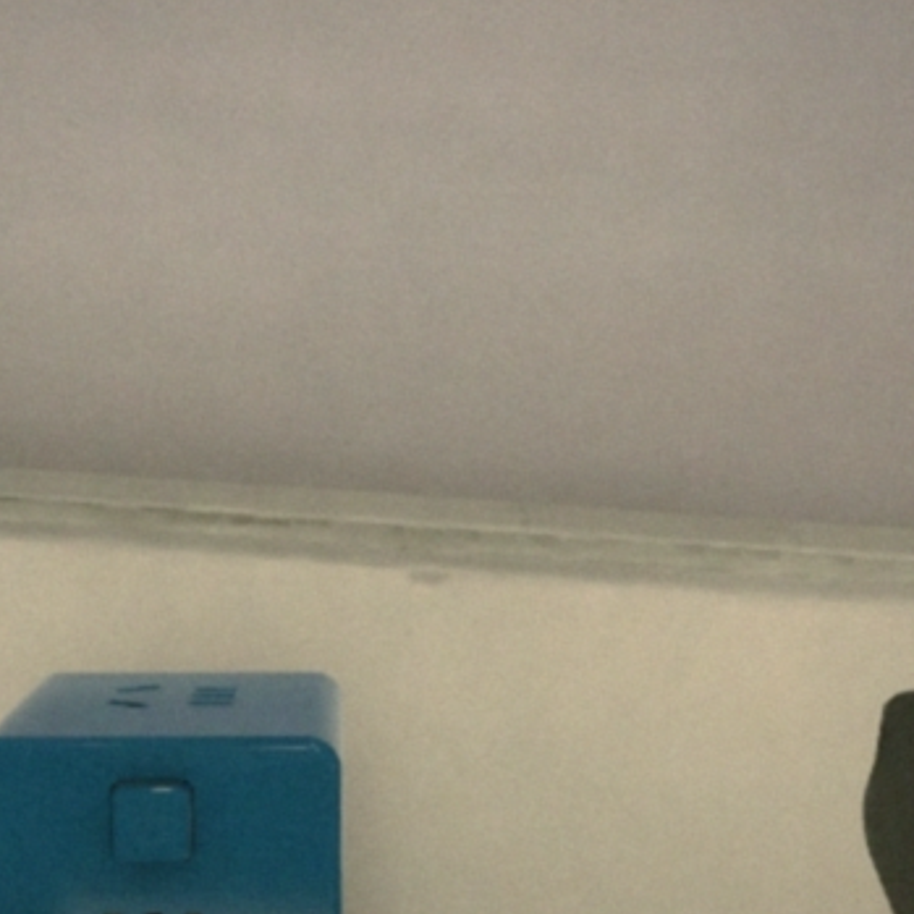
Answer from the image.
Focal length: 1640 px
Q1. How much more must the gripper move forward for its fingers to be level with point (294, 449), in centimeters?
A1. Roughly 28.7 centimeters ahead of the tips.

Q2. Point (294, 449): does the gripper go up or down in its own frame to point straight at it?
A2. Shift down.

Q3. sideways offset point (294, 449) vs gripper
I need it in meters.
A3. Best guess: 0.016 meters left.

